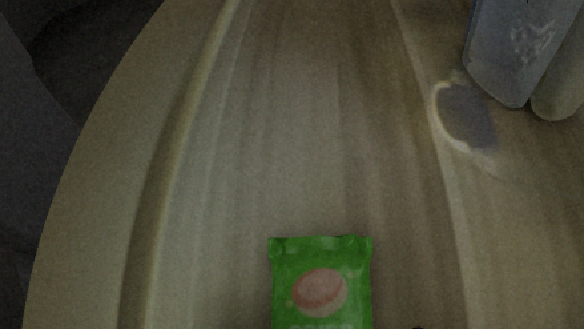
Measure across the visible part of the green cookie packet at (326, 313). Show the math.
Physical size ≈ 4.4 cm
Edges: (271, 316), (372, 312)
Size in the image = sqrt((372 - 271)^2 + (316 - 312)^2) = 101 px
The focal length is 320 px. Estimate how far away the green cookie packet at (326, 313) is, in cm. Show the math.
Depth = focal length * physical size / size in the image = 320 * 4.4 / 101 = 13.9 cm
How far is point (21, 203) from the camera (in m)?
0.219
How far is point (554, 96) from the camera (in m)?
0.176
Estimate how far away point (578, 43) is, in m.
0.137
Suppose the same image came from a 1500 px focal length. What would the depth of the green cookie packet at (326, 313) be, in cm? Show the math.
Depth = focal length * physical size / size in the image = 1500 * 4.4 / 101 = 65.3 cm
